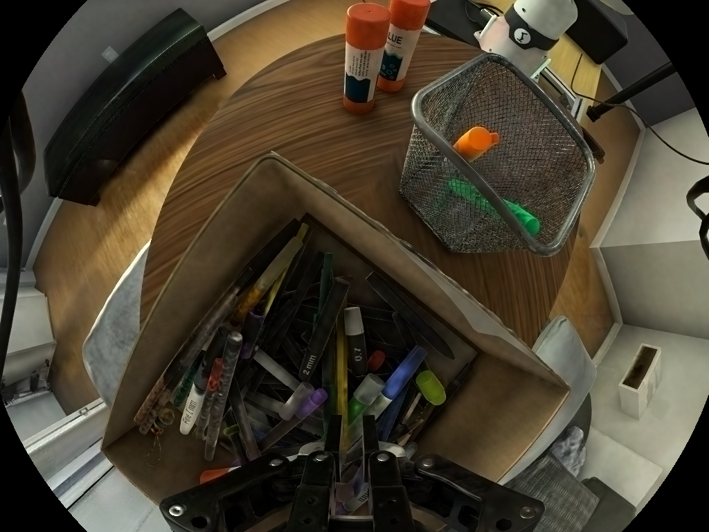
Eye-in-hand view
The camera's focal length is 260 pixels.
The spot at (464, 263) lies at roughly 21cm from the camera.
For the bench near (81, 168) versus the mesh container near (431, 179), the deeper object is the bench.
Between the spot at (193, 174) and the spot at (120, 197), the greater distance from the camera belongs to the spot at (120, 197).
